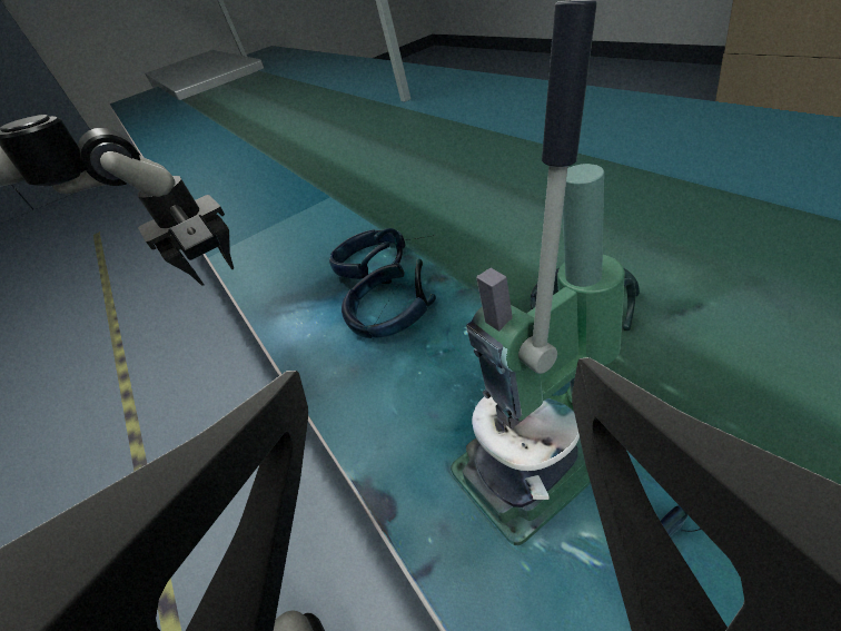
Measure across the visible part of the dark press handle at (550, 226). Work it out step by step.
Actual span ≈ 24.6 cm
Edges: (534, 371), (576, 0)
Span in the image = √((576 − 534)² + (371 − 0)²) = 373 px
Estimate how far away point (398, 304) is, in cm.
84.6
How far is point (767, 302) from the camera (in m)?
0.669
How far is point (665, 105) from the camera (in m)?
1.234
